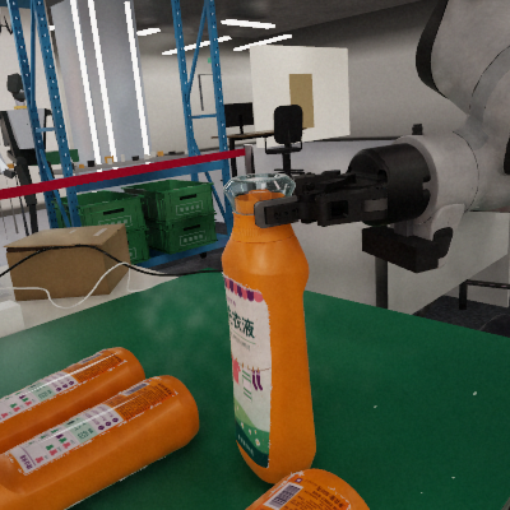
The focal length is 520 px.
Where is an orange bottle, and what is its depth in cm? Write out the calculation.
Pixel: (273, 421)
Edge pixels: (230, 348), (307, 346)
Size in pixels = sqrt((307 - 230)^2 + (348 - 346)^2) = 77 px
Physical size: about 7.5 cm
Depth = focal length * physical size / size in pixels = 520 * 7.5 / 77 = 50.6 cm
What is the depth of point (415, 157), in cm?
47.1
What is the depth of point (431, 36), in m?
0.51
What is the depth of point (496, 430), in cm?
54.9
